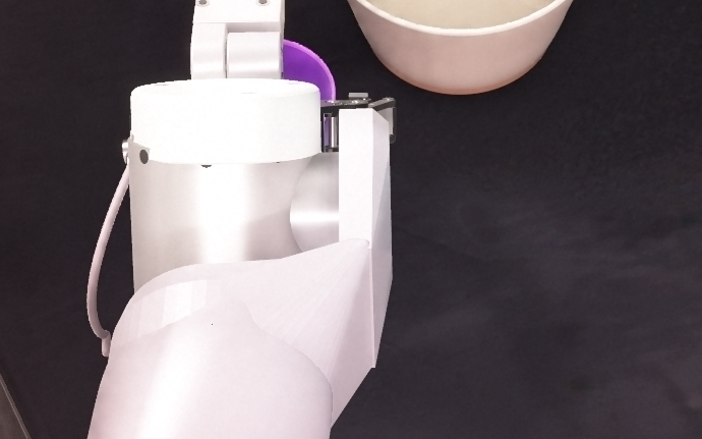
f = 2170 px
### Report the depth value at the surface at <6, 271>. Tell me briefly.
The scene depth at the surface at <6, 271> is 100.1 cm.

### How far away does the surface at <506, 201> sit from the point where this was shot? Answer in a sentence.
The distance from the camera to the surface at <506, 201> is 101.3 cm.

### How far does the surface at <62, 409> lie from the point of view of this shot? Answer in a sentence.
The camera's distance to the surface at <62, 409> comes out to 96.0 cm.

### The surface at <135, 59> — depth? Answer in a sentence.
From where the picture was taken, the surface at <135, 59> is about 106.6 cm away.

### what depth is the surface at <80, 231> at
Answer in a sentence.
The z-distance from the camera to the surface at <80, 231> is 101.2 cm.

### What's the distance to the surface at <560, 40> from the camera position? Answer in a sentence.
In this image, the depth of the surface at <560, 40> is roughly 106.4 cm.

